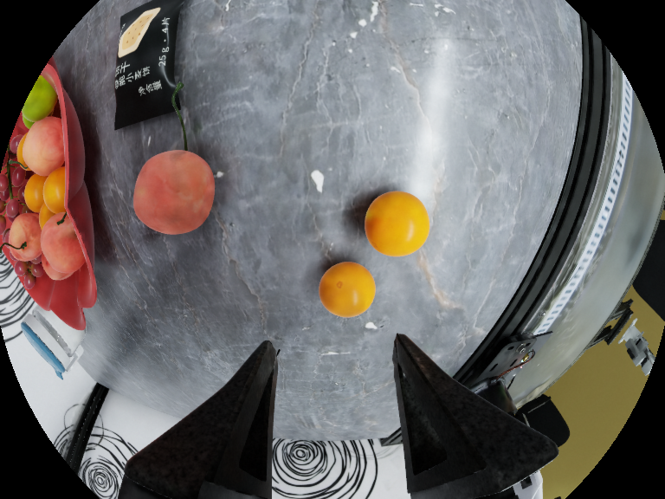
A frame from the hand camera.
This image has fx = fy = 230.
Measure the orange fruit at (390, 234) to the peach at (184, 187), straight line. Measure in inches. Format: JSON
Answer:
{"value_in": 3.6}
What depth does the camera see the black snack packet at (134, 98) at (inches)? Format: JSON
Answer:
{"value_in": 3.0}
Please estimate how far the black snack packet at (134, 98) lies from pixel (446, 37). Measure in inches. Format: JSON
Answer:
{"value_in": 6.8}
